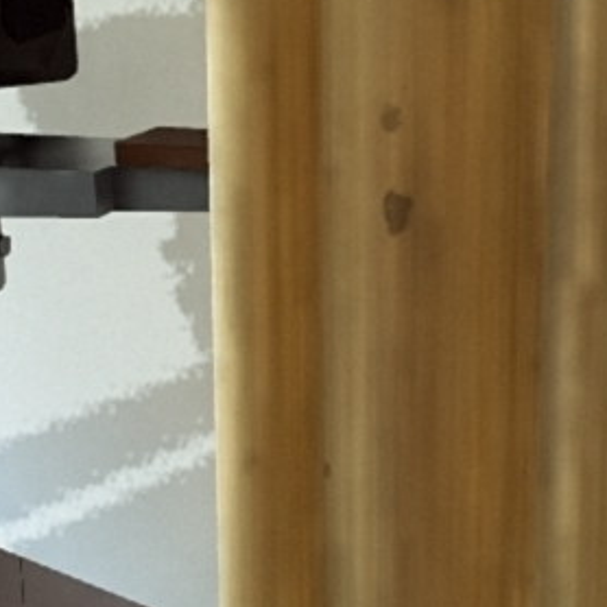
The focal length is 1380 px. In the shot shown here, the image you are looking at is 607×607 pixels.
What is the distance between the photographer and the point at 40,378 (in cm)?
64.7

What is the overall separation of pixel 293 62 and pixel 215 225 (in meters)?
0.014

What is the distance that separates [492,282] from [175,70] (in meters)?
0.459

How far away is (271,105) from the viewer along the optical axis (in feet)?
0.344

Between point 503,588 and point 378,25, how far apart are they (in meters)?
0.045

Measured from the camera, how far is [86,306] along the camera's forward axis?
2.021ft

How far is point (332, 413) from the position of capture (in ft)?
0.358

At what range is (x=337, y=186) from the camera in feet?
0.348

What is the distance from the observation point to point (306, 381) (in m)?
0.109

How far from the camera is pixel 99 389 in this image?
624mm

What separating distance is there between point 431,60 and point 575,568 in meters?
0.041

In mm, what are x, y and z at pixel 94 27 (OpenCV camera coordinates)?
(-83, -110, 573)

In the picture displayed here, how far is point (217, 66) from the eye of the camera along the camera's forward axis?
0.106 metres

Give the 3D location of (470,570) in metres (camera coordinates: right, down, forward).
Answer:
(0.013, 0.021, 0.108)

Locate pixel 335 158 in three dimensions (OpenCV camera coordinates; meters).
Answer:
(0.002, -0.011, 0.106)

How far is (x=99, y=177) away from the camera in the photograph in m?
0.186
